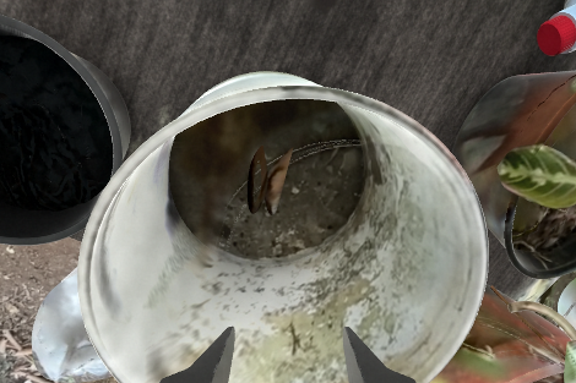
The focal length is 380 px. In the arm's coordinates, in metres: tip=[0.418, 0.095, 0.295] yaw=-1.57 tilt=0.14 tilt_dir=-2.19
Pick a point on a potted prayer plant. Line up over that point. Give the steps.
Potted prayer plant: pixel (528, 171)
Going straight down, the gripper lands at: (260, 163)
Offset right in the image ≈ 0.186 m
Offset up in the image ≈ 0.011 m, ignoring height (the point only appears below the landing spot because of the viewpoint)
Image right, in the arm's axes = (cos(yaw), sin(yaw)) = (cos(-1.57), sin(-1.57)) = (0.001, -1.000)
Image up, in the arm's axes = (-sin(yaw), cos(yaw)) = (1.000, 0.001)
Move = offset right · image right + offset up · image up = 0.186 · (0.001, -1.000) + 0.011 · (1.000, 0.001) = (0.011, -0.186) m
Target = tip + move = (0.418, 0.095) + (0.011, -0.186) = (0.429, -0.091) m
Length of the move = √(0.011² + (-0.186)²) = 0.186 m
Lined up before moving (within 0.02 m)? 0.186 ≥ 0.02, so no
